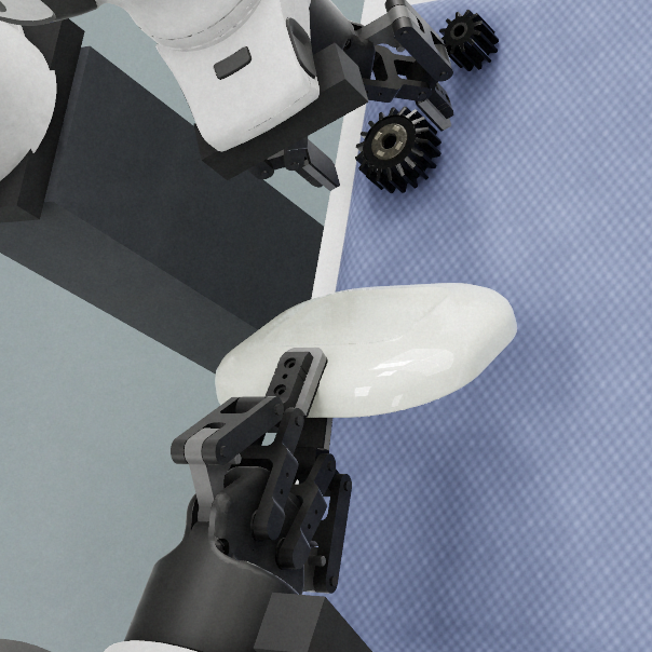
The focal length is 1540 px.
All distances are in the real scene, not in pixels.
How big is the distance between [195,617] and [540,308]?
0.329m

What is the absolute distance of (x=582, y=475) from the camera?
32.99 inches

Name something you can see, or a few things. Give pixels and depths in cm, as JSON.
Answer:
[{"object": "white plate", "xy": [429, 363], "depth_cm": 73.6}]

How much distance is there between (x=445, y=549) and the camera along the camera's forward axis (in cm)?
86.6

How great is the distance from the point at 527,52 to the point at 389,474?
0.909 ft

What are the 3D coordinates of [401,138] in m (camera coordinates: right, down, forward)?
(0.047, -0.116, 0.954)

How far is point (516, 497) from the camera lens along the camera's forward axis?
33.61 inches

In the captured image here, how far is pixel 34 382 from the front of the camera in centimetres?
213.0

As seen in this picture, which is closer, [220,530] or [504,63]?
[220,530]

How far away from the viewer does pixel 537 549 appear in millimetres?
836

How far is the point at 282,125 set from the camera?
800mm

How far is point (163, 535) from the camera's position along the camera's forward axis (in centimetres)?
191.9

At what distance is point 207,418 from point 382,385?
8.8 centimetres

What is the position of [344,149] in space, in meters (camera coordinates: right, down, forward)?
(0.013, -0.120, 1.044)

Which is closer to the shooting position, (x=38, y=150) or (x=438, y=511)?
(x=438, y=511)

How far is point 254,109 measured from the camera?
77.3 centimetres

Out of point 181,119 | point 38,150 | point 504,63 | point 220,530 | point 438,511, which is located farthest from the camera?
point 181,119

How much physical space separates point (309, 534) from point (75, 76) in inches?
25.43
